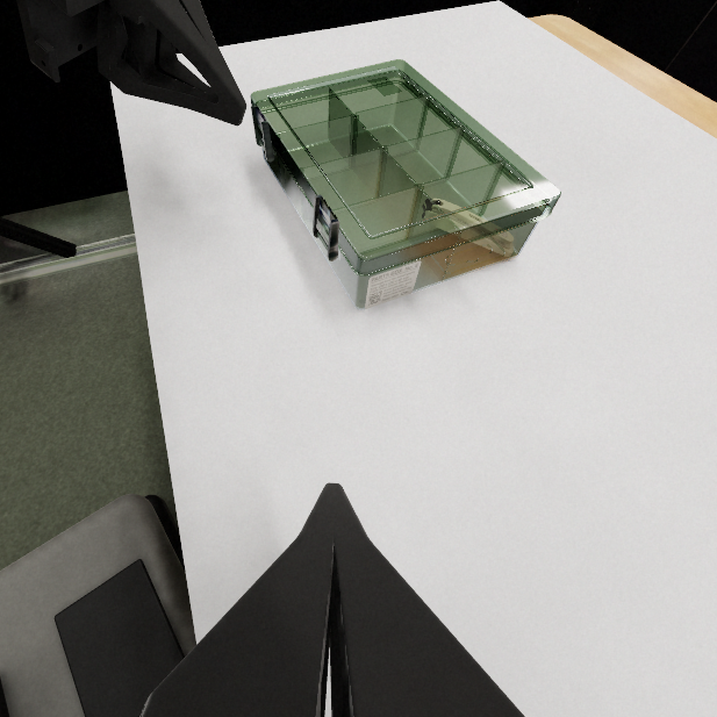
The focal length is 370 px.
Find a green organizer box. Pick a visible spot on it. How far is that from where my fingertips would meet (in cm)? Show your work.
Where the fingertips would meet: at (333, 503), depth ~ 11.5 cm
Green organizer box: at (391, 174), depth ~ 23.2 cm
Ahead = object depth - fingertip depth = 23.2 - 11.5 = 11.7 cm
Right of the fingertips ~ 4.2 cm
Down from the fingertips ~ -17.1 cm
Total distance = sqrt(ahead**2 + right**2 + down**2) = sqrt(11.7**2 + 4.2**2 + (-17.1)**2) = 21.1 cm
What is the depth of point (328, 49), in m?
0.424
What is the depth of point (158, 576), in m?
0.625
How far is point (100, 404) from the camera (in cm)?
100.1
